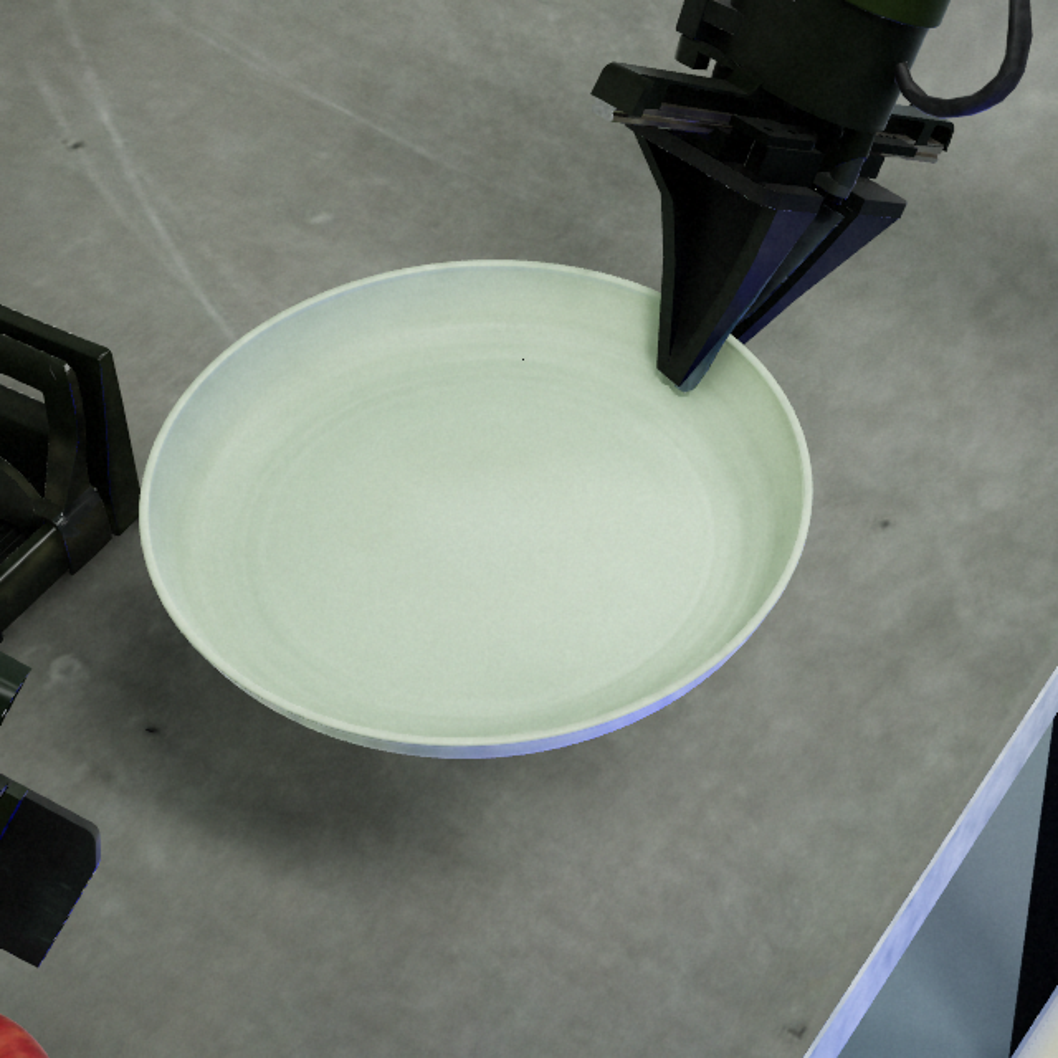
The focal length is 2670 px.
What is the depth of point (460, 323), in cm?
85.0
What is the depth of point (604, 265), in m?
1.065
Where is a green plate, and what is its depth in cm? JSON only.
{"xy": [496, 460], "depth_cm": 81.5}
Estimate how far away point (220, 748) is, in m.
0.889
